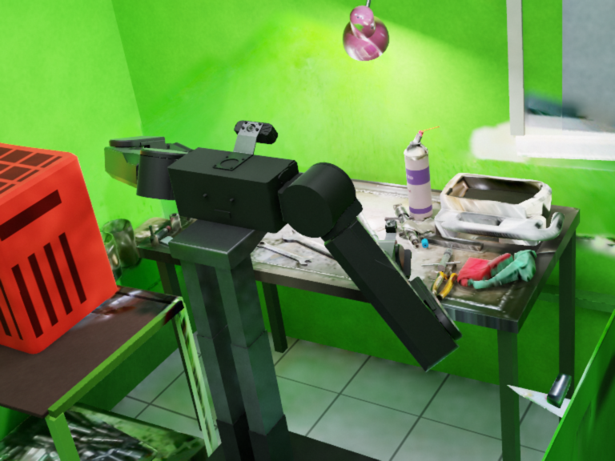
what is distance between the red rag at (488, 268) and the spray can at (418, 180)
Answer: Roughly 1.2 feet.
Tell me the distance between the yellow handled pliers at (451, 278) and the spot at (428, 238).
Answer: That's roughly 0.7 feet.
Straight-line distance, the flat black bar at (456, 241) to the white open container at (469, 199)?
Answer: It comes to 0.4 feet.
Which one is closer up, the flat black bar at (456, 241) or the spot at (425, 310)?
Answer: It's the spot at (425, 310).
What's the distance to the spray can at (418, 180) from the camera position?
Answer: 8.0 feet from the camera.
